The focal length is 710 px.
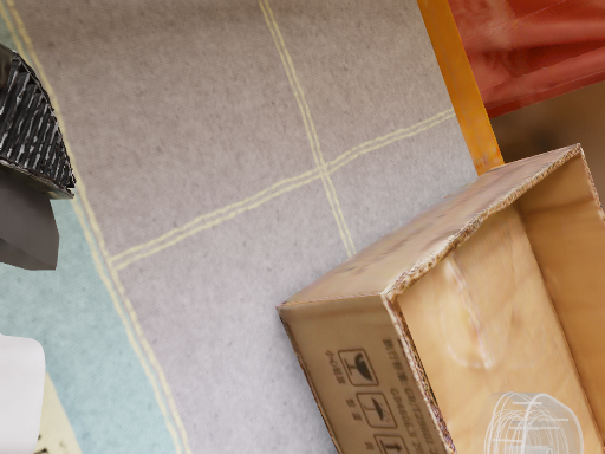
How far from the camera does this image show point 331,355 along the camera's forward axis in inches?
13.98

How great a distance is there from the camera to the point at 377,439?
0.36m

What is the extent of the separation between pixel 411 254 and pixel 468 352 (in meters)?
0.12

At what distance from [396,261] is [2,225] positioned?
239 mm

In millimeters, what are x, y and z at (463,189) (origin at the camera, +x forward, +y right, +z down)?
(488, 111, -26)

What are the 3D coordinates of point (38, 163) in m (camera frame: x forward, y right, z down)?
(0.161, -0.060, -0.014)

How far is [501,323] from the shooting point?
1.597 ft

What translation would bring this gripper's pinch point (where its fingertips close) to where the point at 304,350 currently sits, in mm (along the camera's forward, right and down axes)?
(178, 69, 19)

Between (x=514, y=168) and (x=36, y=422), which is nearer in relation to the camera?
(x=36, y=422)

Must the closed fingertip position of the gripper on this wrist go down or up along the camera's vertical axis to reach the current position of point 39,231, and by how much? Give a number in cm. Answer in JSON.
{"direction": "up", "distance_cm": 4.4}

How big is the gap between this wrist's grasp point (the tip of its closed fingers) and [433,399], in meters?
0.19

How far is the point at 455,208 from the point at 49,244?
0.975 ft

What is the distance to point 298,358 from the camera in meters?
0.37

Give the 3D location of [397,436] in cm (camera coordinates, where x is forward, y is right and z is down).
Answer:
(34.6, 4.6, 10.2)

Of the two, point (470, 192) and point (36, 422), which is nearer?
point (36, 422)

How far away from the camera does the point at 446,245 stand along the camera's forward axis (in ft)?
1.16

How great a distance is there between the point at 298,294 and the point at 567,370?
0.27m

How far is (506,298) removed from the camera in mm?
497

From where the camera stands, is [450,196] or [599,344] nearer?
[450,196]

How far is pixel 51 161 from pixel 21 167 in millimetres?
14

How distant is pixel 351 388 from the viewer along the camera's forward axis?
355 mm

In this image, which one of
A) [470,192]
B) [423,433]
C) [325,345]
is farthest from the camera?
[470,192]

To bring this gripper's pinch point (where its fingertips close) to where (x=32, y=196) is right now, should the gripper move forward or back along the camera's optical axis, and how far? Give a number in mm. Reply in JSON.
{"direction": "back", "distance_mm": 22}

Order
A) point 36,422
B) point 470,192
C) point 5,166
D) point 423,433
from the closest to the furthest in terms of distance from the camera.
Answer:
point 5,166 < point 36,422 < point 423,433 < point 470,192

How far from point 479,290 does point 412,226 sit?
8.0 centimetres

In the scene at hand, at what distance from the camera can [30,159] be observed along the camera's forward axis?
158mm

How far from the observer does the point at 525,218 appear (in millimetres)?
530
